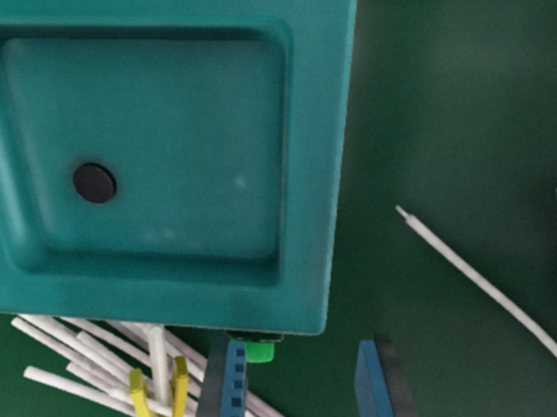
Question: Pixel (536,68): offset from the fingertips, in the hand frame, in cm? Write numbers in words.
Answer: right eight centimetres / up five centimetres / forward eight centimetres

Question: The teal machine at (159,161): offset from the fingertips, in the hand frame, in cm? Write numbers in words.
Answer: left four centimetres / up four centimetres / forward three centimetres

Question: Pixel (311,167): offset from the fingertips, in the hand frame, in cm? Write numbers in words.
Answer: right zero centimetres / up four centimetres / forward two centimetres

